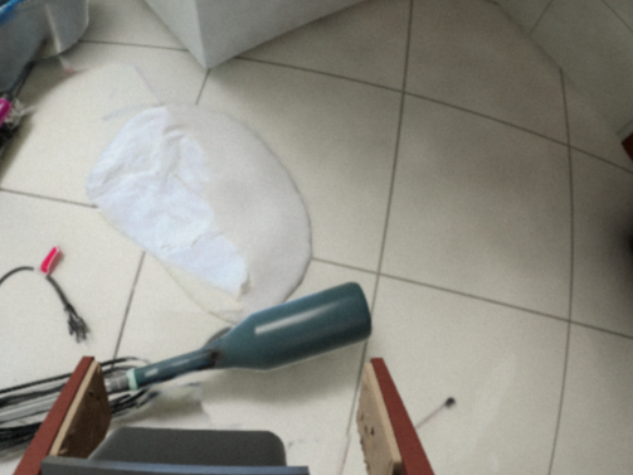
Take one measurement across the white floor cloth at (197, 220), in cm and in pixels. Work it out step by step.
True size ≈ 30.1 cm
Edge pixels: (159, 263), (266, 145)
Size in the image = sqrt((266 - 159)^2 + (263 - 145)^2) = 159 px
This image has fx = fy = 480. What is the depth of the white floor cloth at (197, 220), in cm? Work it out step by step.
Depth = focal length * true size / size in the image = 480 * 30.1 / 159 = 90.9 cm
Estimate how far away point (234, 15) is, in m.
0.813
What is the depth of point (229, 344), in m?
0.725
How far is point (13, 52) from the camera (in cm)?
88.8
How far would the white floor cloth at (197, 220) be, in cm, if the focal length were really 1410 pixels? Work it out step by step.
Depth = focal length * true size / size in the image = 1410 * 30.1 / 159 = 266.9 cm
